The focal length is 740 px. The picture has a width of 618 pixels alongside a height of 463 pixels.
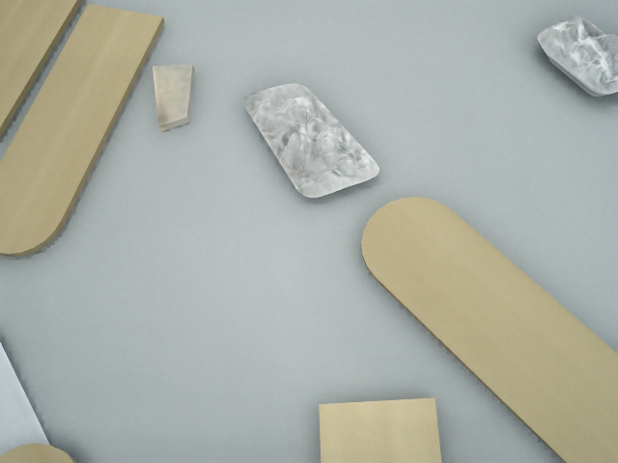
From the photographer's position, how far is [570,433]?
11.6 cm

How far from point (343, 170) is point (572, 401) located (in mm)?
57

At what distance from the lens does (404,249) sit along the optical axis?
0.133 m

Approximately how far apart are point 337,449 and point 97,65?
97mm

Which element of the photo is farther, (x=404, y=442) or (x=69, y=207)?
(x=69, y=207)

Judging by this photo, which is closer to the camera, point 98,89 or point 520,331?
point 520,331

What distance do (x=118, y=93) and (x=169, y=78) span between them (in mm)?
11

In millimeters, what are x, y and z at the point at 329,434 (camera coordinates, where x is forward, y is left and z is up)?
(120, -3, -33)

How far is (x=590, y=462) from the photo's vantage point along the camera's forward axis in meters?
0.113

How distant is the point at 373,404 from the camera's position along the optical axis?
0.398 feet

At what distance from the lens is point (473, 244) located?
13.1cm

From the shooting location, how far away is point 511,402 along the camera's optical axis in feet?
0.390

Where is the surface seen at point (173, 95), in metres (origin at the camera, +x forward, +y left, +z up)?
(0.154, 0.028, 0.028)

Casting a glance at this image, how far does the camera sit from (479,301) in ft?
0.416

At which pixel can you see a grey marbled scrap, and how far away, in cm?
[281,121], 14.5 cm

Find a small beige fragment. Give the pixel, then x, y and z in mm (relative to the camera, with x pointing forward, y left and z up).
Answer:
(167, 94), at (155, 30, 29)

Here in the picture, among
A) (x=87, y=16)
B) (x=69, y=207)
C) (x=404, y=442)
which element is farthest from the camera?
(x=87, y=16)

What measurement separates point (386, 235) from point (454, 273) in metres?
0.014

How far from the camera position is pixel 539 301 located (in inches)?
4.94

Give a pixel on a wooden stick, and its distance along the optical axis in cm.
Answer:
[575, 406], 11.7 cm
